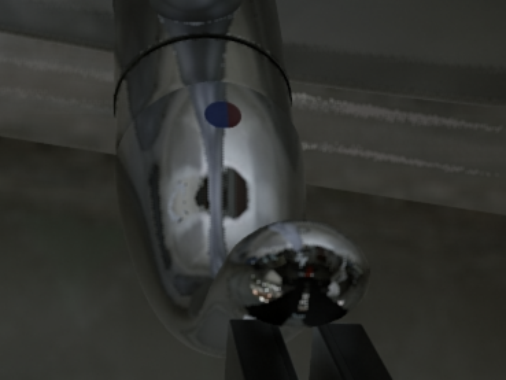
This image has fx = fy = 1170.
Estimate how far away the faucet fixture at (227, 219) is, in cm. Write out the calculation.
Actual size ~ 4.4 cm
Endpoints: (134, 271), (305, 177)
Size in the image = sqrt((305 - 134)**2 + (271 - 177)**2) = 195 px
Distance from the camera = focal length * actual size / size in the image = 1170 * 4.4 / 195 = 26.4 cm
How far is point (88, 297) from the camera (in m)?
0.381
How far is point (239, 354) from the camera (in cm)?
15.3
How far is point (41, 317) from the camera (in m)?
0.371
